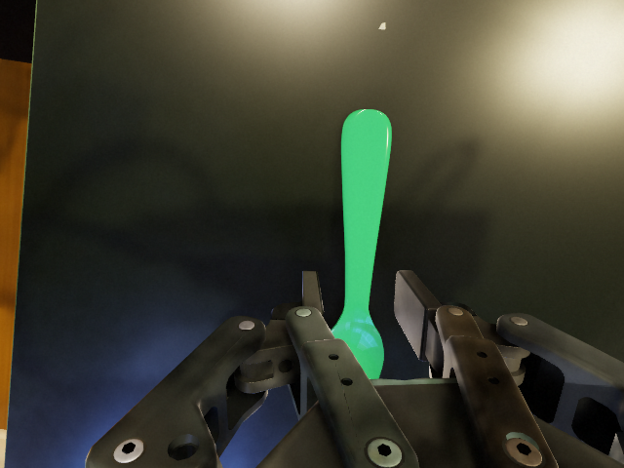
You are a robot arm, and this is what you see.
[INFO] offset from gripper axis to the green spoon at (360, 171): Right 0 in, then up 2 in.
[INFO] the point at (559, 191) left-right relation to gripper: Right.
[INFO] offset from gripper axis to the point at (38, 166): Left 6 in, then up 2 in.
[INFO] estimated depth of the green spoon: 6 in.
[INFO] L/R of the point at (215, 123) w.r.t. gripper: Left.
